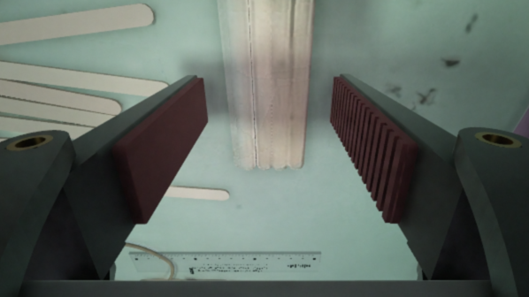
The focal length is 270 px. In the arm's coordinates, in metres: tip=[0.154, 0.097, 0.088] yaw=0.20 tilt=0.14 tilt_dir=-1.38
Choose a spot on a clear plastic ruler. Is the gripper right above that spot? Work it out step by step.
Clear plastic ruler: pixel (241, 265)
Going straight down, the gripper lands at: (269, 84)
Gap right in the image ≈ -0.027 m
Gap up in the image ≈ -0.164 m
Image right, in the arm's axes = (cos(yaw), sin(yaw)) = (cos(0.20), sin(0.20)) = (0.980, 0.199)
Image up, in the arm's axes = (-sin(yaw), cos(yaw)) = (-0.199, 0.980)
Move = gap right * image right + gap up * image up = -0.027 * (0.980, 0.199) + (-0.164) * (-0.199, 0.980) = (0.006, -0.166) m
Target = tip + move = (0.154, 0.097) + (0.006, -0.166) = (0.160, -0.069) m
Length of the move = sqrt(0.006^2 + (-0.166)^2) = 0.166 m
Lined up (within 0.02 m)? 0.166 >= 0.02, so no
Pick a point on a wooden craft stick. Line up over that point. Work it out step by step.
Wooden craft stick: pixel (118, 86)
Going straight down, the gripper lands at: (269, 84)
Gap right in the image ≈ -0.081 m
Gap up in the image ≈ -0.001 m
Image right, in the arm's axes = (cos(yaw), sin(yaw)) = (cos(0.20), sin(0.20)) = (0.980, 0.199)
Image up, in the arm's axes = (-sin(yaw), cos(yaw)) = (-0.199, 0.980)
Move = gap right * image right + gap up * image up = -0.081 * (0.980, 0.199) + (-0.001) * (-0.199, 0.980) = (-0.079, -0.017) m
Target = tip + move = (0.154, 0.097) + (-0.079, -0.017) = (0.075, 0.080) m
Length of the move = sqrt((-0.079)^2 + (-0.017)^2) = 0.081 m
Lined up before moving (within 0.02 m)? 0.081 >= 0.02, so no
